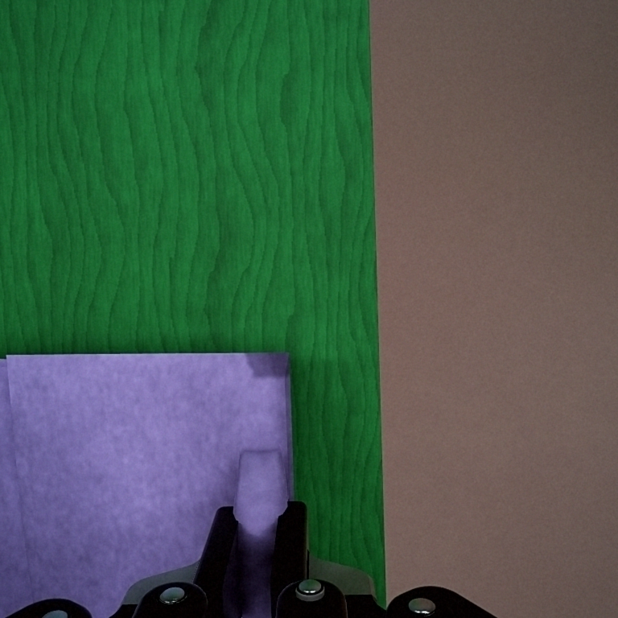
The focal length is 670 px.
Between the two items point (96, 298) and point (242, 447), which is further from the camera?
point (96, 298)

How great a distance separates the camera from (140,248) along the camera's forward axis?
0.182 m

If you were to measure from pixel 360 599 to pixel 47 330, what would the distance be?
11.4 cm

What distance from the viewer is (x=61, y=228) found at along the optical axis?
181mm

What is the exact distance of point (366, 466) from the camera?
190mm

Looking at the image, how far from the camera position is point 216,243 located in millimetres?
182

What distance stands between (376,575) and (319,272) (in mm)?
90

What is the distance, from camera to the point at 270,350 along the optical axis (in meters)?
0.186

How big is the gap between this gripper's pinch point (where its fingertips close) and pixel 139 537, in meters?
0.038

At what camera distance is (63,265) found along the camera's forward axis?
0.599ft

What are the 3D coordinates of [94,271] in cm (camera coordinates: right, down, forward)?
(-5.9, -1.0, 18.3)

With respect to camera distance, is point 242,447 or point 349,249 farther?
point 349,249

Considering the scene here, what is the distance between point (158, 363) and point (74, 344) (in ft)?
0.100

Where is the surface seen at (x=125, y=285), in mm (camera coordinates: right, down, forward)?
(-51, -7, 183)

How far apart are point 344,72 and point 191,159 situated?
47mm

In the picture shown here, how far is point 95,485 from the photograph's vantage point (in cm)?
17.7

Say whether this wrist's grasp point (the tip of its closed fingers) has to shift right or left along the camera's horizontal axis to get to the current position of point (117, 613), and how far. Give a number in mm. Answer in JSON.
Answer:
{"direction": "left", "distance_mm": 23}

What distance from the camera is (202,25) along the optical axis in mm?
175

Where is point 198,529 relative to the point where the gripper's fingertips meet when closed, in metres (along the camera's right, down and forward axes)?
(-0.017, 0.000, 0.011)

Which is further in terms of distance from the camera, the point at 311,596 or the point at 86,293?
the point at 86,293

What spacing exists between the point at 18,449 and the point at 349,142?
0.397 feet

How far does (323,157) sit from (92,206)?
2.51 inches

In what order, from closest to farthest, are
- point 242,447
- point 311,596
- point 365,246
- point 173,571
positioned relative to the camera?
point 311,596, point 173,571, point 242,447, point 365,246

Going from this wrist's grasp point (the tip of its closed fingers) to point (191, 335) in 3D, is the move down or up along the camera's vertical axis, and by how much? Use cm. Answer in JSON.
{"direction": "up", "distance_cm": 4.9}

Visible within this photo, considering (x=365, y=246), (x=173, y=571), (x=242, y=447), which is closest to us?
(x=173, y=571)

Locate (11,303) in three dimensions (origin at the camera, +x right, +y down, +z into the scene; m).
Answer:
(-0.082, -0.001, 0.184)

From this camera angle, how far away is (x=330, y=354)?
18.6cm
